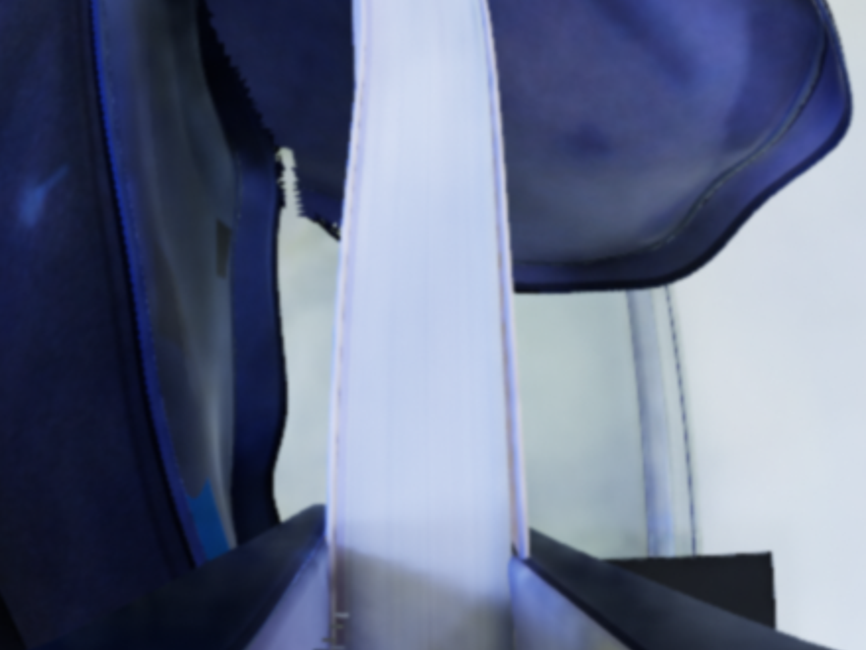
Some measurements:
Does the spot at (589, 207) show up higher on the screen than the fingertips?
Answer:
Yes
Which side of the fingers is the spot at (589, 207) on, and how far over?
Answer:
Right: 3.8 inches
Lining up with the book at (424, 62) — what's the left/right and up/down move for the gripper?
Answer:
Right: 0.1 inches; up: 2.3 inches
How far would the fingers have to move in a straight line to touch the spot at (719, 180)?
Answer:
Approx. 10.1 inches
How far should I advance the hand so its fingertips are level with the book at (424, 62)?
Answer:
Approx. 0.8 inches
